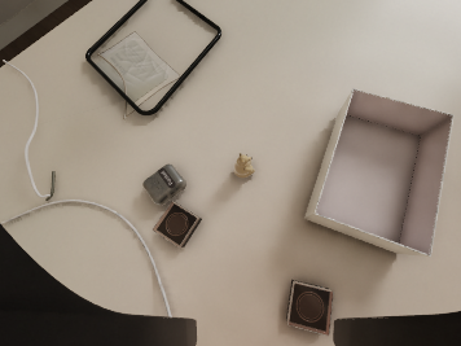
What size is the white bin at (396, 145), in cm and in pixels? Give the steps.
Real size ≈ 17.4 cm
Opposite edges: (366, 242), (403, 101)
Size in pixels = √((403 - 366)² + (242 - 101)²) = 146 px
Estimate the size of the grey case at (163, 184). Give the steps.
Real size ≈ 4.6 cm
Opposite edges: (150, 195), (179, 173)
Size in pixels = √((179 - 150)² + (195 - 173)²) = 36 px
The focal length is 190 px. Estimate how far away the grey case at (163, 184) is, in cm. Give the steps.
Distance = focal length · real size / size in pixels = 190 · 4.6 / 36 = 24.3 cm
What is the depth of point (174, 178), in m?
0.250
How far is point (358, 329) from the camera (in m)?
0.073
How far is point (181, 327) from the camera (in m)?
0.073
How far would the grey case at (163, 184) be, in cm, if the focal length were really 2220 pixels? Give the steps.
Distance = focal length · real size / size in pixels = 2220 · 4.6 / 36 = 283.7 cm
